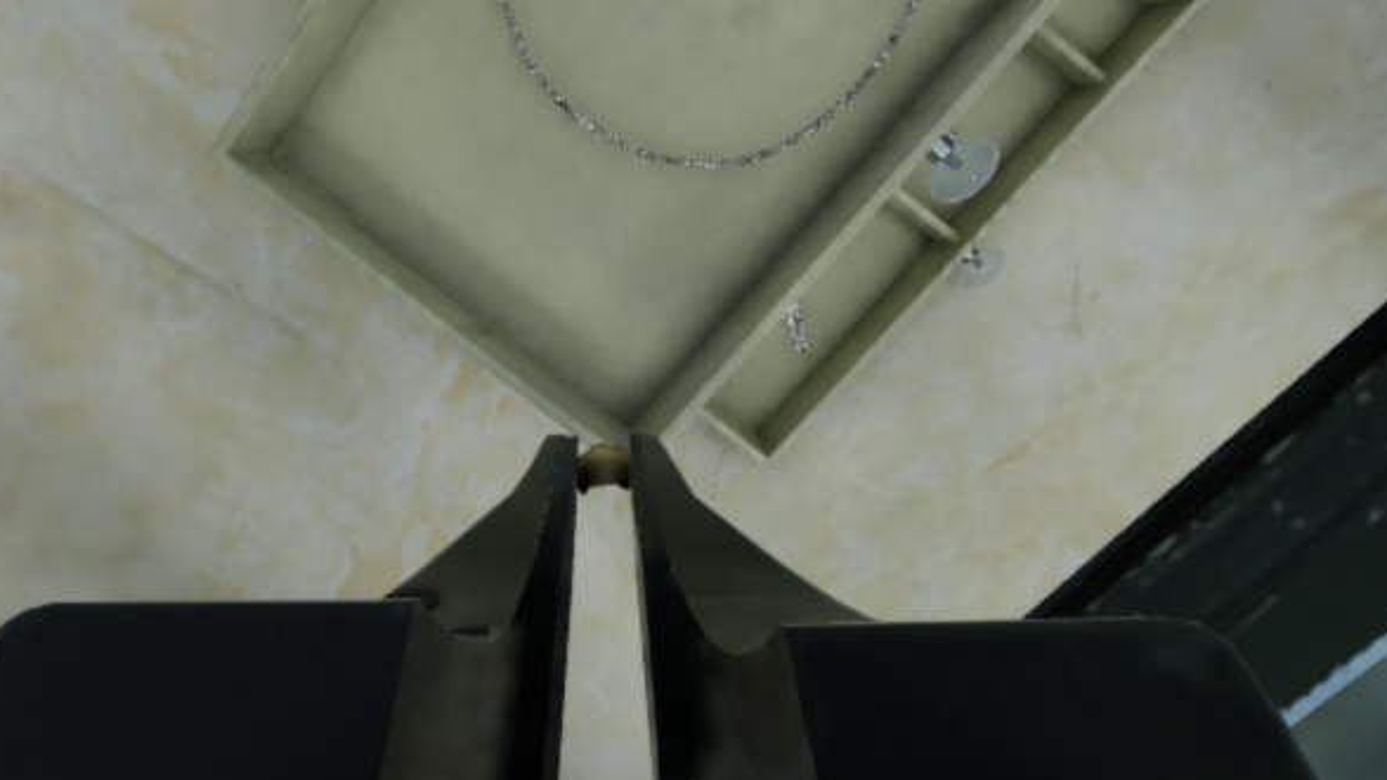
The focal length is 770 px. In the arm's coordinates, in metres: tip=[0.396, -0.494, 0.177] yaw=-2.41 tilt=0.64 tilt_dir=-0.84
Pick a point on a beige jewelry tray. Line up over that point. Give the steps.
Beige jewelry tray: pixel (575, 317)
Where the gripper would land: (602, 329)
Error right in the picture ≈ -0.008 m
Error up in the picture ≈ 0.003 m
Picture right, in the arm's axes = (cos(yaw), sin(yaw)) = (cos(-2.41), sin(-2.41)) = (-0.744, -0.668)
Picture up, in the arm's axes = (-sin(yaw), cos(yaw)) = (0.668, -0.744)
Move = error right · picture right + error up · picture up = -0.008 · (-0.744, -0.668) + 0.003 · (0.668, -0.744) = (0.008, 0.003) m
New position = tip + move = (0.396, -0.494) + (0.008, 0.003) = (0.404, -0.491) m
Length of the move = √(0.008² + 0.003²) = 0.009 m
Already lined up (within 0.02 m)? 0.009 < 0.02, so yes
